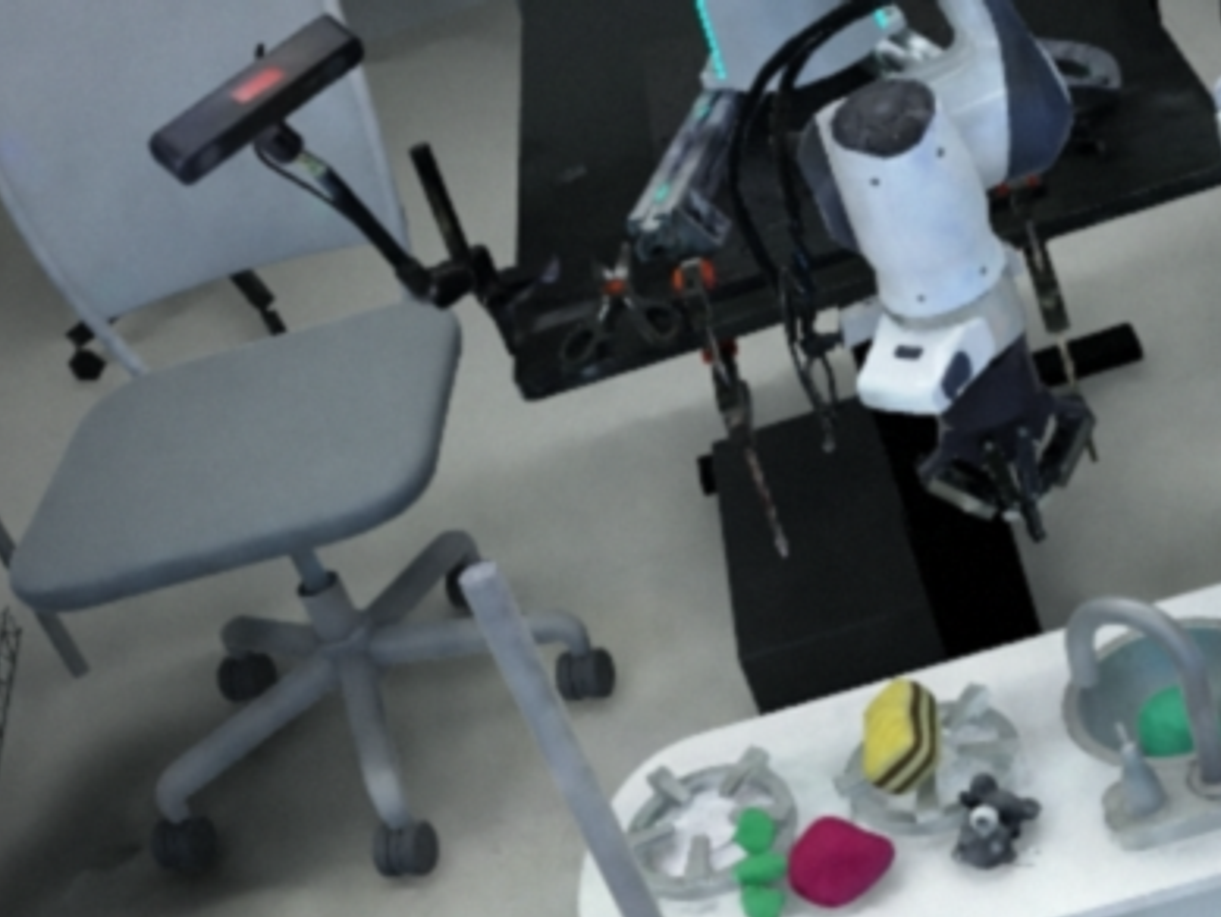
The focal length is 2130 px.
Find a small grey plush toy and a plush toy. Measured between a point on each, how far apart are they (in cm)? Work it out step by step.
Small grey plush toy: at (1005, 808), depth ≈ 145.2 cm
Plush toy: at (823, 862), depth ≈ 144.0 cm
Gap in the image plane ≈ 12.9 cm
Depth gap = 145.2 − 144.0 = 1.2 cm
Straight-line distance = √(gap in the image plane² + depth gap²) = √(12.9² + 1.2²) = 13.0 cm
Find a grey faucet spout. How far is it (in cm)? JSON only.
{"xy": [1175, 632], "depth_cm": 135.8}
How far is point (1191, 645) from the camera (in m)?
1.362
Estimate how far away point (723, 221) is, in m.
1.749
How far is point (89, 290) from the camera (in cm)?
247.3
